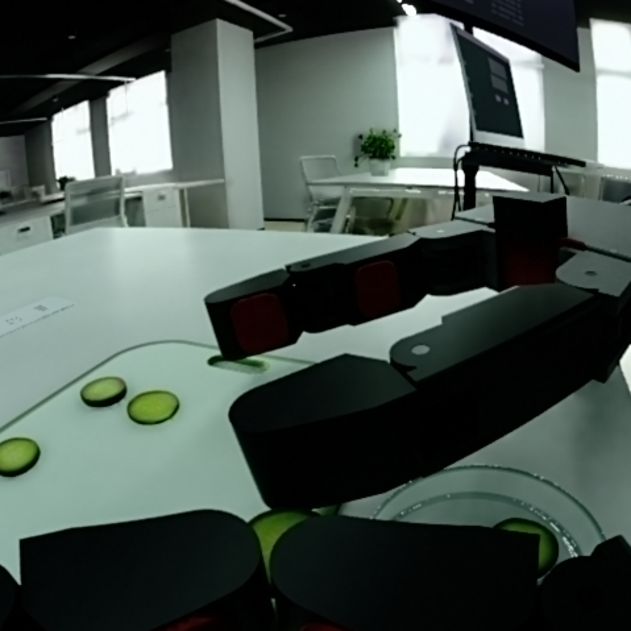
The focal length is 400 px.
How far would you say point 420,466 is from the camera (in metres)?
0.12

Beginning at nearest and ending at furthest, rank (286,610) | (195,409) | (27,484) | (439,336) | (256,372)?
(286,610)
(439,336)
(27,484)
(195,409)
(256,372)

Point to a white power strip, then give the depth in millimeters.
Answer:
(16, 316), 382 millimeters

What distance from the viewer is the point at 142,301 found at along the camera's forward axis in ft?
1.40

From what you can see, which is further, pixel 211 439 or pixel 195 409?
pixel 195 409

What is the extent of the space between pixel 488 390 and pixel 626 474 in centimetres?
12.9

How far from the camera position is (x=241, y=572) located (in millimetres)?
66

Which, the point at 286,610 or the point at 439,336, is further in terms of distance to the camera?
the point at 439,336

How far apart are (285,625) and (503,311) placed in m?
0.12

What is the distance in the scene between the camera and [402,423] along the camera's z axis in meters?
0.11

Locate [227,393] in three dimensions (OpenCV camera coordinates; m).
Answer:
(-0.055, 0.049, 0.243)

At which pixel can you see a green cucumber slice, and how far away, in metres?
(98, 387), 0.235 metres

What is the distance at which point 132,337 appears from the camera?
334mm

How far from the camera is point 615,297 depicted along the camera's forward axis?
0.12m

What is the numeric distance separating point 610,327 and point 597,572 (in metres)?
0.12

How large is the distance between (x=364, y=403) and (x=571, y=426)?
17.1 centimetres

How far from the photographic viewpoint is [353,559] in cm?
6.9

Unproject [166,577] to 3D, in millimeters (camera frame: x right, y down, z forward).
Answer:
(-28, 53, 63)

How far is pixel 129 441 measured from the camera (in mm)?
195
